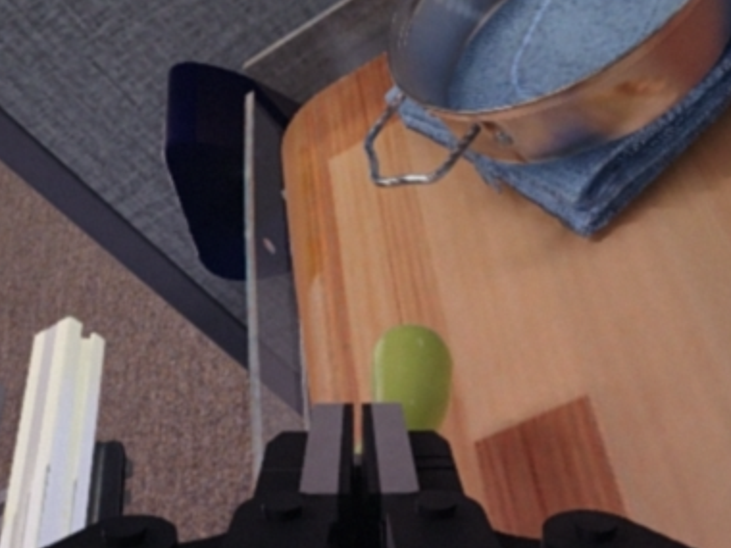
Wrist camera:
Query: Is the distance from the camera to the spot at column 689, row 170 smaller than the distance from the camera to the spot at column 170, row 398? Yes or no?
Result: yes
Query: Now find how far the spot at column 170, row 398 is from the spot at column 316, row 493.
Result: 1091 mm
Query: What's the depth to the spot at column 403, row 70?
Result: 274 mm
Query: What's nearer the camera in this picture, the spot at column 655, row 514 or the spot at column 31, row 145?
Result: the spot at column 655, row 514
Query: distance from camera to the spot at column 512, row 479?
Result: 219 mm
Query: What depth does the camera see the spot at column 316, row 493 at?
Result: 122 mm
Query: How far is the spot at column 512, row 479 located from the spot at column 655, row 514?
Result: 35 mm
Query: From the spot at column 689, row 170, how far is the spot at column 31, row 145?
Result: 272 mm
